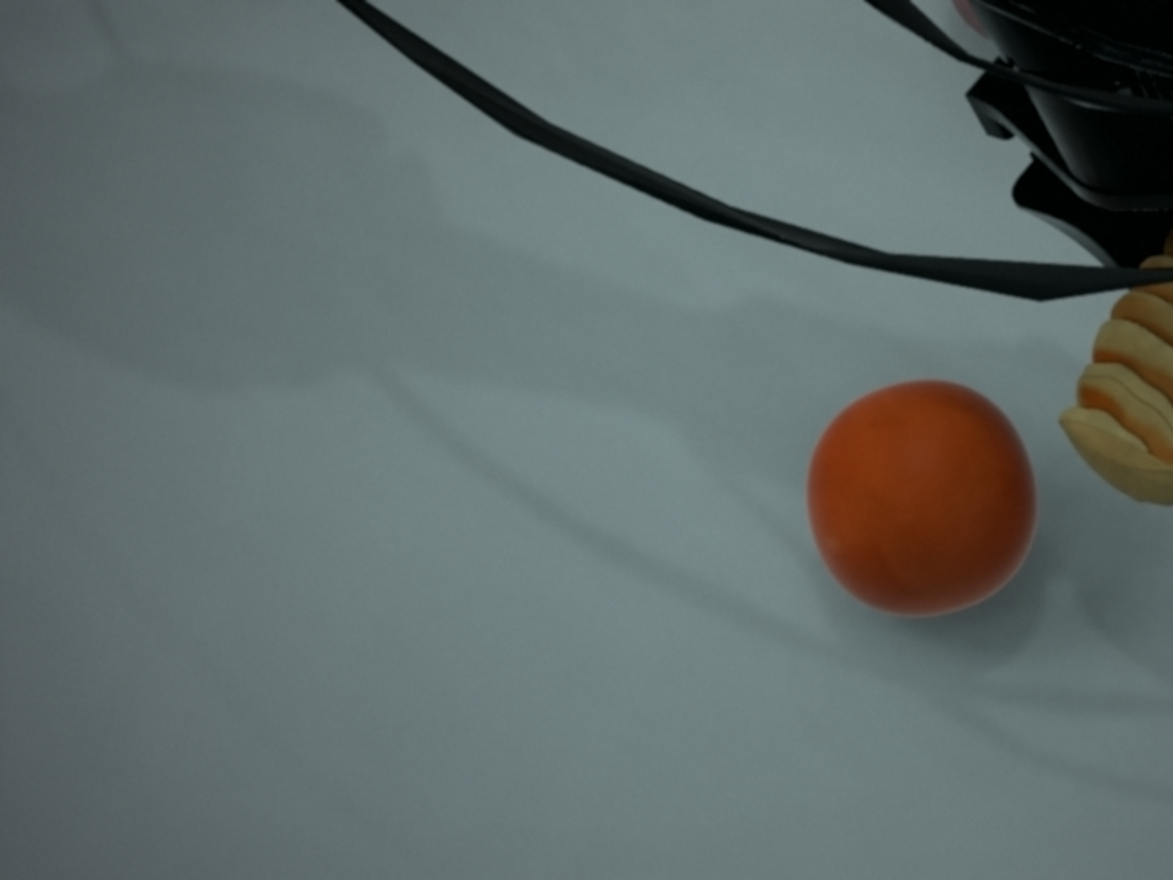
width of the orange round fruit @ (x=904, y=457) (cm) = 7.4
